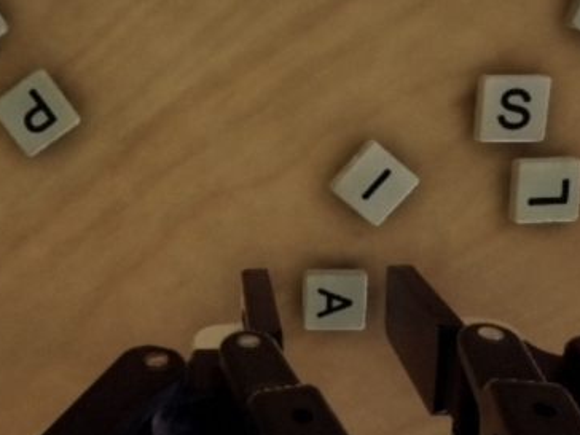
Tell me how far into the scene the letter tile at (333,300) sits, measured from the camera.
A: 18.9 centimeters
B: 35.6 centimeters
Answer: A: 18.9 centimeters
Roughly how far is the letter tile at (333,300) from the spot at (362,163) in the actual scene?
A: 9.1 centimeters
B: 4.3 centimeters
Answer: B: 4.3 centimeters
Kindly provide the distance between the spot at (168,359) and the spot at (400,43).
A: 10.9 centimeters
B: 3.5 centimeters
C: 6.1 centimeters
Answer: A: 10.9 centimeters
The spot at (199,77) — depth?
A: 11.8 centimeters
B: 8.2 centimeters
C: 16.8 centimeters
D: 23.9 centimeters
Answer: C: 16.8 centimeters
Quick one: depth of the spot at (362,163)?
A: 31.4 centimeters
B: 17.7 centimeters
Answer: B: 17.7 centimeters
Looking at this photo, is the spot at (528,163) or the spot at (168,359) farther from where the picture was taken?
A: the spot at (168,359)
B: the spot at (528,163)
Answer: B: the spot at (528,163)
